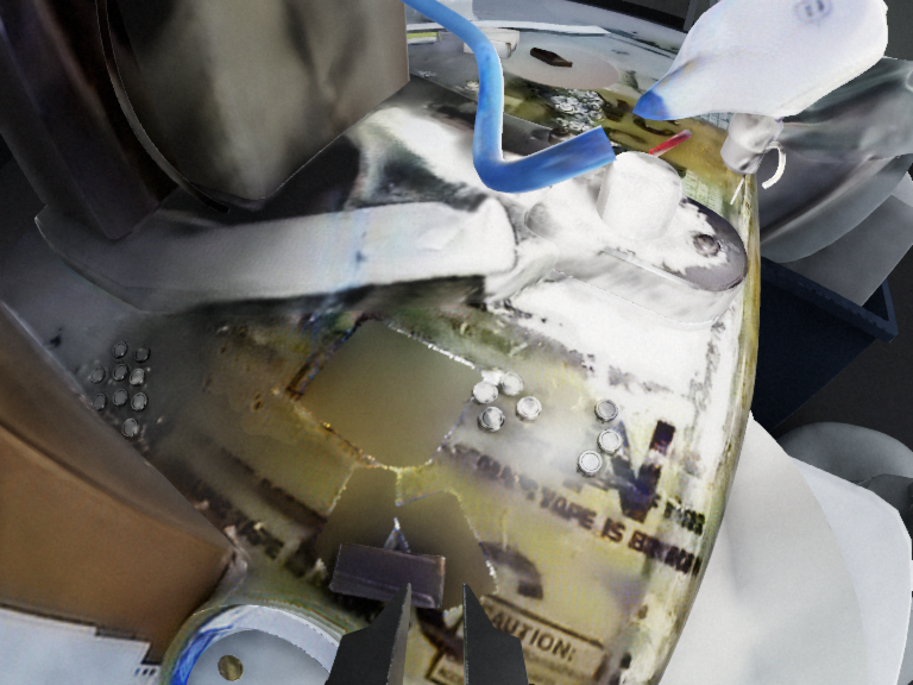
The gripper, to aim squarely at the point at (250,269), must move in the image up.
The planar move that aligns the end effector with the point at (433,186) is 0.2 in to the left and 5.6 in up.
Measured against the claw, the point at (250,269) lies left.
